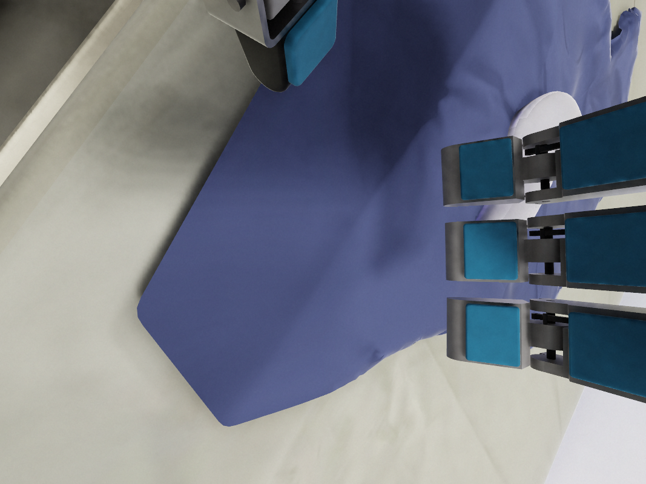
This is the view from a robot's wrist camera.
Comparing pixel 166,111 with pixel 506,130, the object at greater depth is pixel 506,130.
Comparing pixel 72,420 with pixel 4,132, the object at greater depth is pixel 4,132.
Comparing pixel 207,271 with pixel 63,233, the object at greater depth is pixel 207,271.
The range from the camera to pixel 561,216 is 134 millimetres.
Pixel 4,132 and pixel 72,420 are 439 millimetres apart.
